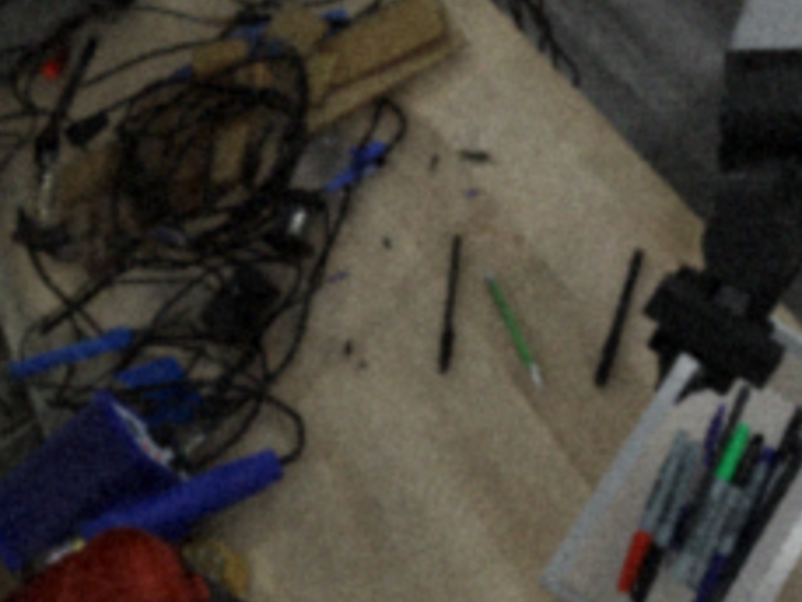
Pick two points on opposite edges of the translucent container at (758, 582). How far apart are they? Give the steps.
Real span ≈ 14.4 cm
Edge pixels: (627, 439), (801, 549)
Apparent span = √((801 - 627)² + (549 - 439)²) = 206 px
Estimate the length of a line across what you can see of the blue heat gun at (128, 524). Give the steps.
Real span ≈ 25.7 cm
Edge pixels: (14, 570), (293, 459)
Apparent span = √((293 - 14)² + (570 - 459)²) = 300 px
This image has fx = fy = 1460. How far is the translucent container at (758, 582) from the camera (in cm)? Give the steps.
Distance = focal length × real span / apparent span = 1460 × 14.4 / 206 = 102.1 cm
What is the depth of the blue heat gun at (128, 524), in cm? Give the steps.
Distance = focal length × real span / apparent span = 1460 × 25.7 / 300 = 125.1 cm
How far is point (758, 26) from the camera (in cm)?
99.6
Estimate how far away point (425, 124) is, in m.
1.561
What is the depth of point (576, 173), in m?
1.445
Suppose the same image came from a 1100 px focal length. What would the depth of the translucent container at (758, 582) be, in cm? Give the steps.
Distance = focal length × real span / apparent span = 1100 × 14.4 / 206 = 76.9 cm
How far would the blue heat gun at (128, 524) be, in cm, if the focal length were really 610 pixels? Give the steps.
Distance = focal length × real span / apparent span = 610 × 25.7 / 300 = 52.3 cm
